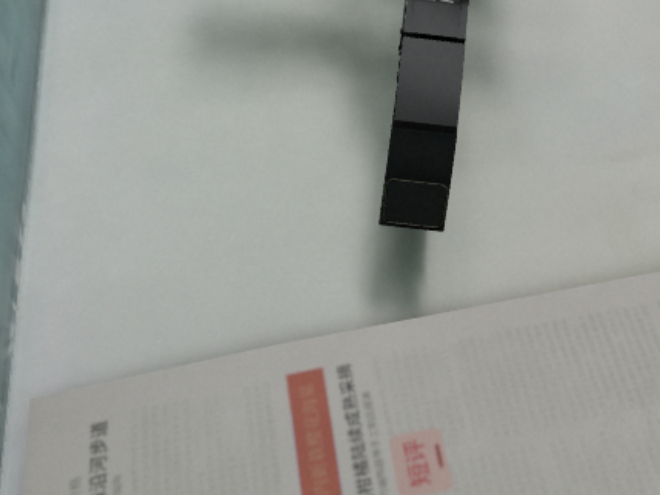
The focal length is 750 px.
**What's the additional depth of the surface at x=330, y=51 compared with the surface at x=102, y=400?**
by 10.8 cm

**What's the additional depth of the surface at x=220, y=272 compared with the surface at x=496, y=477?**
by 6.8 cm

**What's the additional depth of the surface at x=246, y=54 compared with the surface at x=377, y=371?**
by 11.9 cm

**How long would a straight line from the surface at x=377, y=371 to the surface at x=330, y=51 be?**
Straight line: 21.1 cm.

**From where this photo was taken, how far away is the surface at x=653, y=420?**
Roughly 32.0 cm from the viewpoint.

